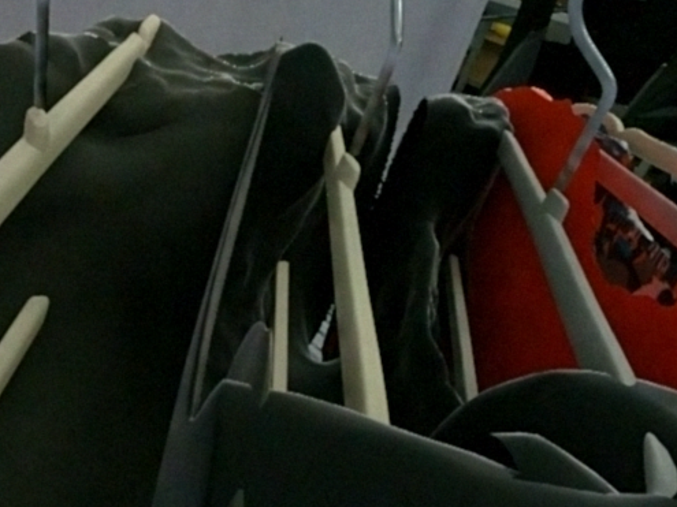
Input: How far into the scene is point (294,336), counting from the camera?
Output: 0.273 metres.
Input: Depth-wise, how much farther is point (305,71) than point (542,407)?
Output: 0.086 metres.
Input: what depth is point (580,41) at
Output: 0.200 metres.
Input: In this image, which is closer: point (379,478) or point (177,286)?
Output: Point (379,478).
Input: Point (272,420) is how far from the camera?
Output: 0.083 metres.
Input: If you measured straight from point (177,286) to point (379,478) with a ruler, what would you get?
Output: 0.166 metres.
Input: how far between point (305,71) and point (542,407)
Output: 0.132 metres.
